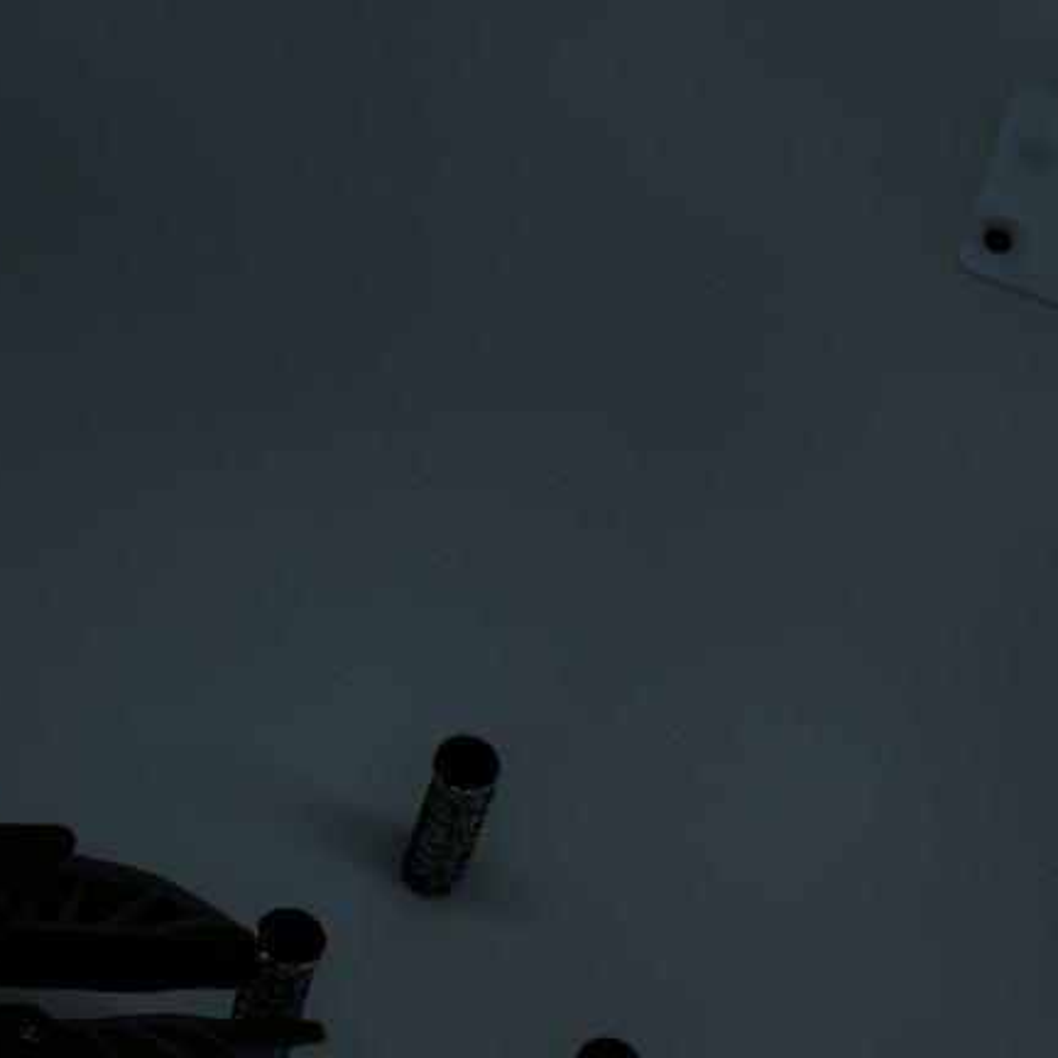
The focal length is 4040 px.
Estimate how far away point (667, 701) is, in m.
1.056
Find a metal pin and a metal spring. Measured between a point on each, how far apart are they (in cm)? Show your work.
Metal pin: at (292, 953), depth ~ 90.1 cm
Metal spring: at (434, 892), depth ~ 101.3 cm
Difference in the image plane ~ 3.3 cm
Depth difference = 101.3 - 90.1 = 11.2 cm
Straight-line distance = sqrt(difference in the image plane**2 + depth difference**2) = sqrt(3.3**2 + 11.2**2) = 11.7 cm
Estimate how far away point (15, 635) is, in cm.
103.7
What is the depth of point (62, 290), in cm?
109.2
